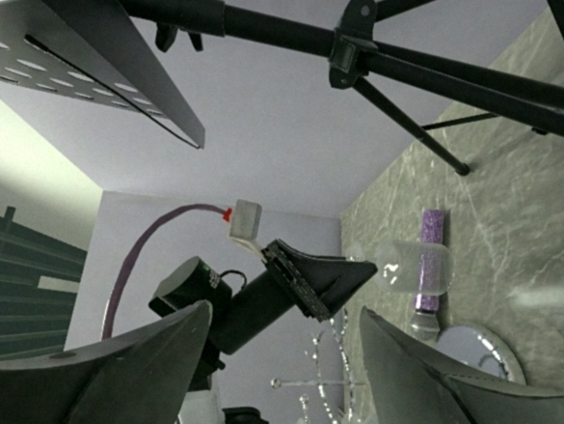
### To get my fingers lined up with the black music stand at (94, 45), which way and how far do I move sideways?
a) right by 8.6 centimeters
b) left by 8.6 centimeters
b

### Does reaching the purple rhinestone microphone at (426, 236) mean moving the hand left or right?
a) left
b) right
b

### Depth to the black music stand at (94, 45), please.
a) 6.7 centimeters
b) 11.2 centimeters
b

